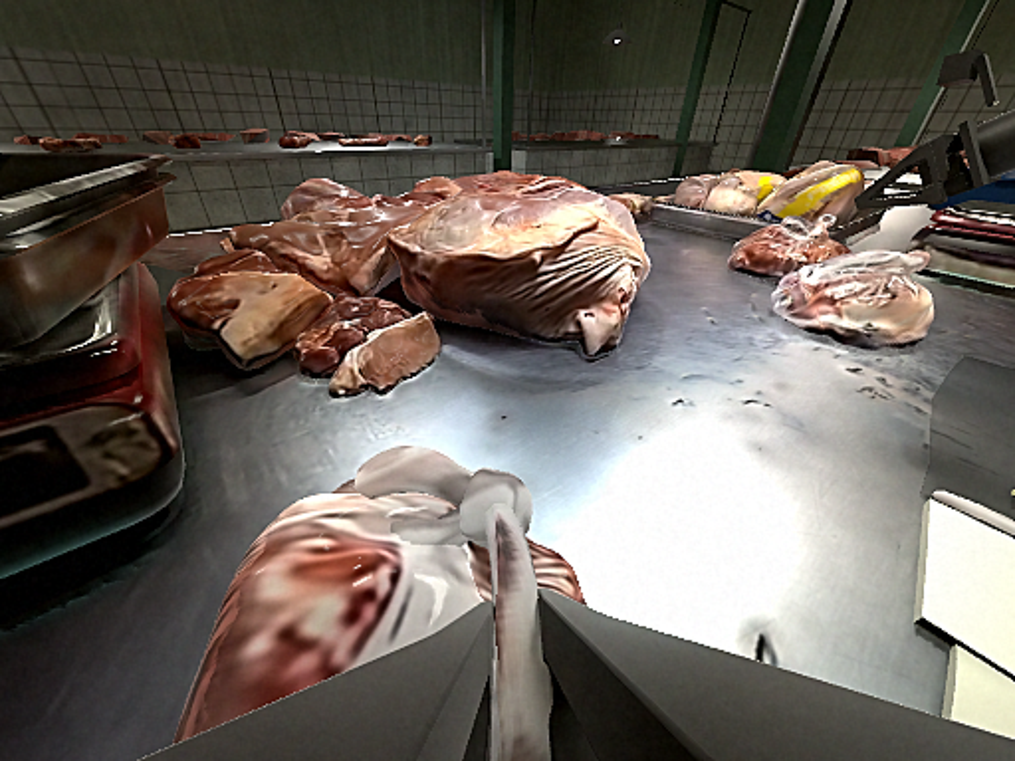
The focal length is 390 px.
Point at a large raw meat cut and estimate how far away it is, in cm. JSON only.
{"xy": [514, 234], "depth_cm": 36.8}
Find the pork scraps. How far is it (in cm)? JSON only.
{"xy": [316, 357], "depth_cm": 34.4}
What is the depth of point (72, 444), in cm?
16.7
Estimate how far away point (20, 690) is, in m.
0.158
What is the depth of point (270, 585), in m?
0.102
